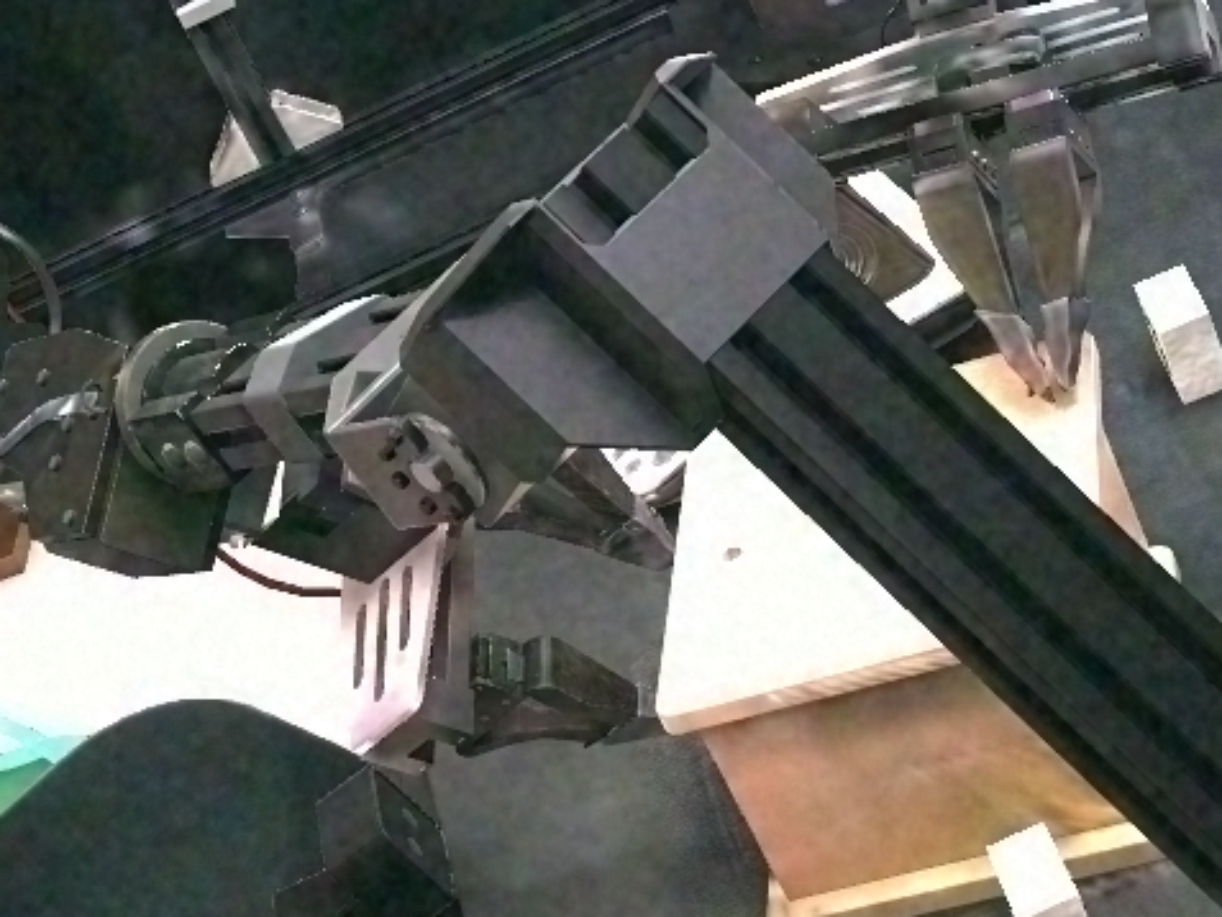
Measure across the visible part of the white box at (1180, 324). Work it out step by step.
True size ≈ 5.0 cm
Edges: (1161, 274), (1206, 394)
Apparent size = √((1206 − 1161)² + (394 − 274)²) = 128 px
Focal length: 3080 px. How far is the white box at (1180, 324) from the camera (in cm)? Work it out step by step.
Distance = focal length × true size ÷ apparent size = 3080 × 5.0 ÷ 128 = 120.3 cm
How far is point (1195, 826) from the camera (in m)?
0.631
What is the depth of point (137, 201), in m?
1.644
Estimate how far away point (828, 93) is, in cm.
103.4
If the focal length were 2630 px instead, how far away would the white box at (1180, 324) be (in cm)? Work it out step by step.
Distance = focal length × true size ÷ apparent size = 2630 × 5.0 ÷ 128 = 102.7 cm
